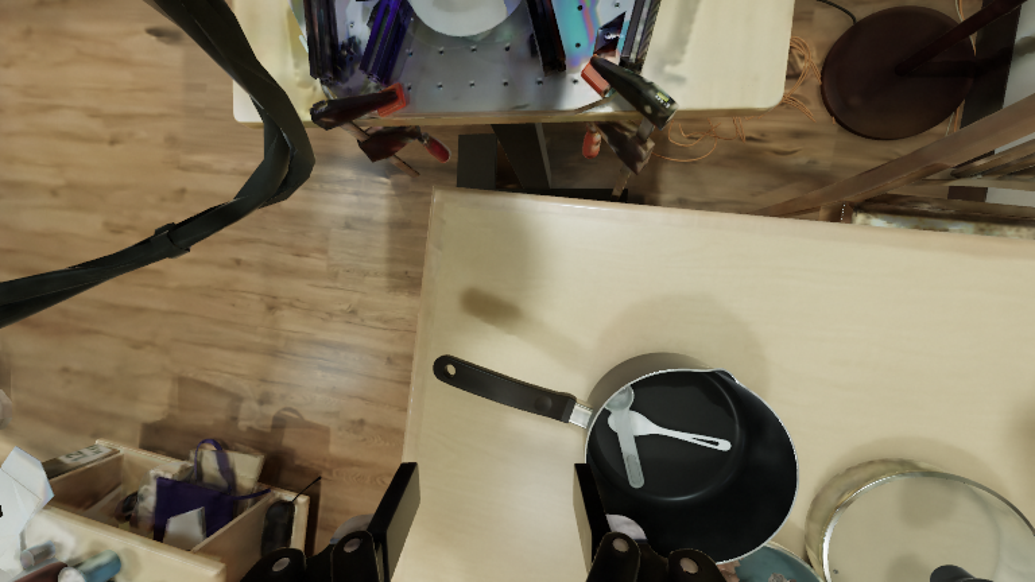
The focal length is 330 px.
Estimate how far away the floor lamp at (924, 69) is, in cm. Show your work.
Actual span ≈ 36.6 cm
Edges: (921, 6), (928, 129)
Span in pixels = √((928 - 921)² + (129 - 6)²) = 123 px
Distance from the camera = focal length · actual span / span in pixels = 330 · 36.6 / 123 = 98.2 cm
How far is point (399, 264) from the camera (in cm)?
130.2
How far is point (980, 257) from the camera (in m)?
0.361
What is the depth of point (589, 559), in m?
0.112
